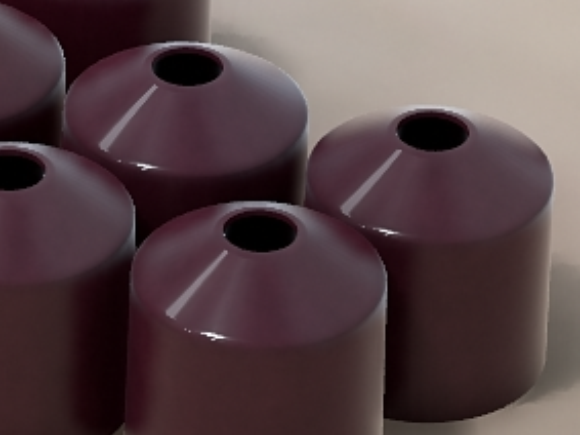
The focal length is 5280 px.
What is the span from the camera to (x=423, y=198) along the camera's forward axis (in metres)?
0.615

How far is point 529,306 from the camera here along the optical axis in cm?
62.5

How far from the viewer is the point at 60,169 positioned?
61.1 cm

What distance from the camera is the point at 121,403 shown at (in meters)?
0.620

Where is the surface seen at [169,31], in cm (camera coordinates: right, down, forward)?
(-1.5, -2.3, 66.0)

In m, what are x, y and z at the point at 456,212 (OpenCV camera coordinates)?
(0.019, -0.001, 0.614)

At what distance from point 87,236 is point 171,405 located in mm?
22

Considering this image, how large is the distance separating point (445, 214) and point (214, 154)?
29 mm

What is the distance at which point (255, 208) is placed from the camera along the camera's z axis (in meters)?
0.606

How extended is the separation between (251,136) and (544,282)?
39 mm

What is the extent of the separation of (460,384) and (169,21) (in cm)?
6.7

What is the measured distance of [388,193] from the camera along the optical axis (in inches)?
24.23

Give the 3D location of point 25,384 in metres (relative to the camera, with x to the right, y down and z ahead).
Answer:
(-0.030, 0.019, 0.609)

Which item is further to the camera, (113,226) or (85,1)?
(85,1)

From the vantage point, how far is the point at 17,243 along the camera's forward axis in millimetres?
603

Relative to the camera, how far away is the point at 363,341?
601mm

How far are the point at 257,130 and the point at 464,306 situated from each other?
3.3cm

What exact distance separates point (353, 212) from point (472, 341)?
2.1 cm

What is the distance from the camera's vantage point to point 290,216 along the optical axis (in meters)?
0.605
